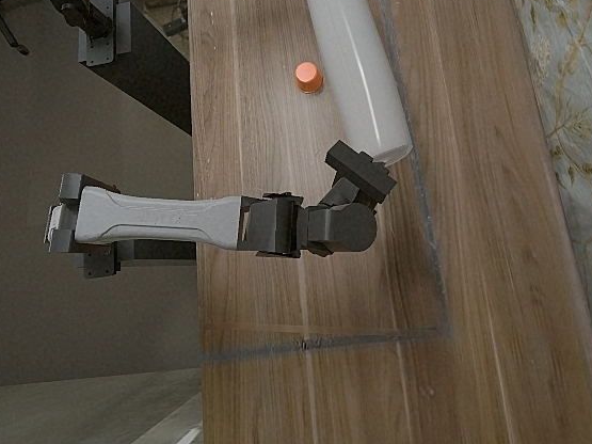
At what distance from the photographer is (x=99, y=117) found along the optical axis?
1974mm

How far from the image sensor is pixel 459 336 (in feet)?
2.237

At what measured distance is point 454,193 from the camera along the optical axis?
70.7 cm

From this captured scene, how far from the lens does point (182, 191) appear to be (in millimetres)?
1822

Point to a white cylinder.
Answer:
(383, 125)

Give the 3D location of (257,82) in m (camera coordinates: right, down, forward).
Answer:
(-0.085, -0.316, 0.830)

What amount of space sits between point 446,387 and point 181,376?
1.211 metres

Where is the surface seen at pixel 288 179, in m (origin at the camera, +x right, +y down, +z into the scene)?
(-0.014, -0.091, 0.789)

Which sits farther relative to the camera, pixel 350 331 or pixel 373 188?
pixel 350 331

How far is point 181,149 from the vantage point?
6.063 ft

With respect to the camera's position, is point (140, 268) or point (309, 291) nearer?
point (309, 291)

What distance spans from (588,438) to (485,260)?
32.8cm

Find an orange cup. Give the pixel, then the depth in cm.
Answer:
(305, 83), 76.6 cm

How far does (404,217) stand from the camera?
725mm

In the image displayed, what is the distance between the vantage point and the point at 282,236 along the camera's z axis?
46.3 cm

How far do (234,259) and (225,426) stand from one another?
0.312m

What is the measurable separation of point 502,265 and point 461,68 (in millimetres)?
408

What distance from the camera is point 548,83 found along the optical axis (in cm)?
62.1
